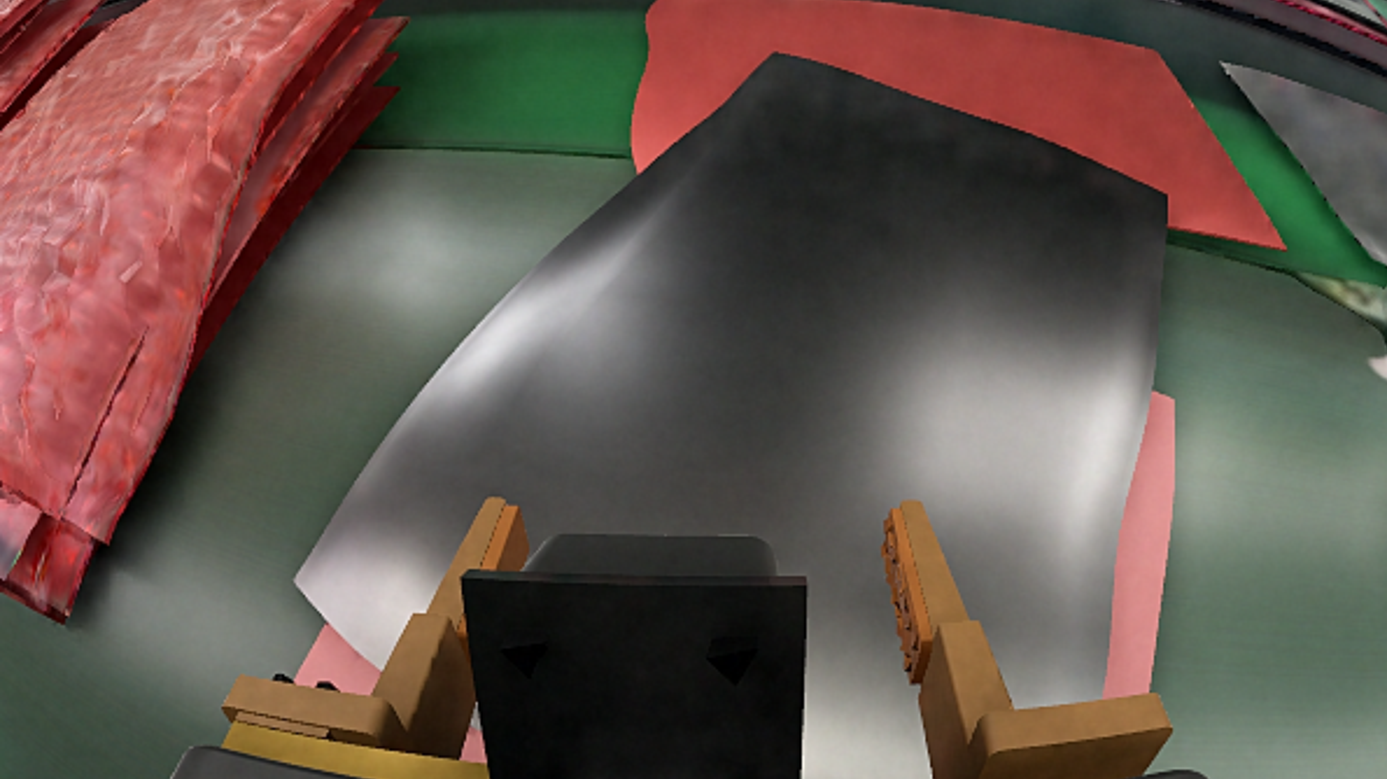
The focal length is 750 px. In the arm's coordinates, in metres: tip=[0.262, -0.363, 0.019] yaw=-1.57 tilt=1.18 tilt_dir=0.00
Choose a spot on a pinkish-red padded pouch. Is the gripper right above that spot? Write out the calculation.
Pinkish-red padded pouch: at (217, 64)
Going straight down, the gripper lands at: (707, 583)
Gap right in the image ≈ -0.192 m
Gap up in the image ≈ 0.167 m
Image right, in the arm's axes = (cos(yaw), sin(yaw)) = (cos(-1.57), sin(-1.57)) = (0.001, -1.000)
Image up, in the arm's axes = (-sin(yaw), cos(yaw)) = (1.000, 0.001)
Move = gap right × image right + gap up × image up = -0.192 × (0.001, -1.000) + 0.167 × (1.000, 0.001) = (0.167, 0.192) m
Goal = tip + move = (0.262, -0.363) + (0.167, 0.192) = (0.429, -0.171) m
Distance to move = √(0.167² + 0.192²) = 0.254 m
Lined up (within 0.02 m)? 0.254 ≥ 0.02, so no
